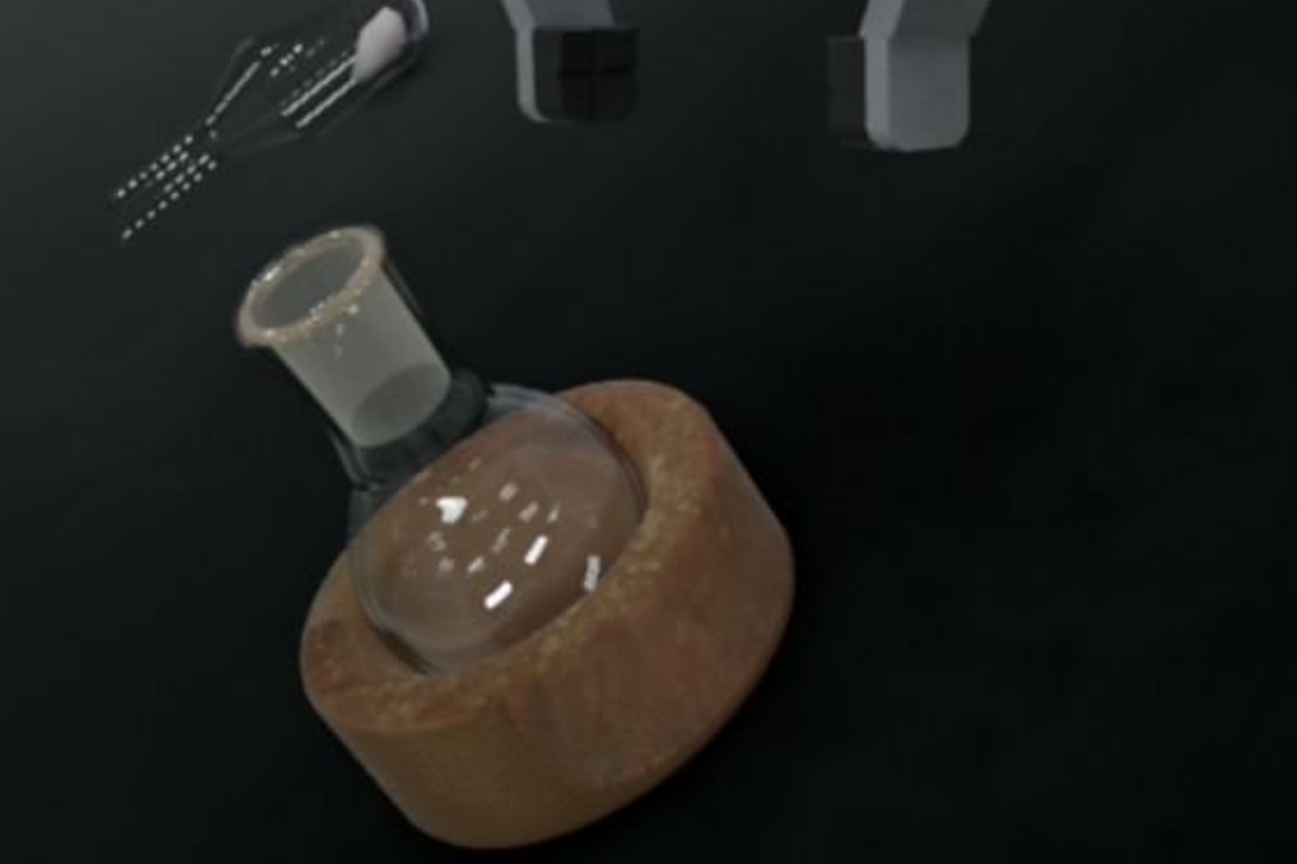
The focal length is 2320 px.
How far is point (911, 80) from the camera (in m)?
0.366
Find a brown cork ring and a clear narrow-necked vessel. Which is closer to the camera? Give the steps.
Brown cork ring: pixel (648, 620), depth: about 35.6 cm
Clear narrow-necked vessel: pixel (336, 43), depth: about 64.9 cm
Compare the depths: 35.6 < 64.9
Closer to the camera: brown cork ring
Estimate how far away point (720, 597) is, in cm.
36.7
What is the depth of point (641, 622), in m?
0.356
